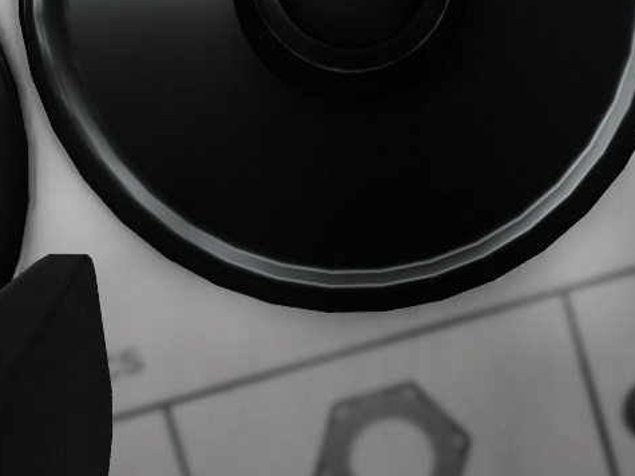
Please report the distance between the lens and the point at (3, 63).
roughly 16.0 centimetres
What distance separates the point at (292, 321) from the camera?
roughly 16.6 centimetres
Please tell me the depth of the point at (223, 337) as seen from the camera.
roughly 16.7 centimetres
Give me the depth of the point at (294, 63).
roughly 15.6 centimetres
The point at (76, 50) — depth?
roughly 15.9 centimetres
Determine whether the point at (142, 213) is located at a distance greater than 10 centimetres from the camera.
yes
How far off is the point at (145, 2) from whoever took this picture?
roughly 15.8 centimetres
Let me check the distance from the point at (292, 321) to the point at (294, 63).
roughly 3.1 centimetres
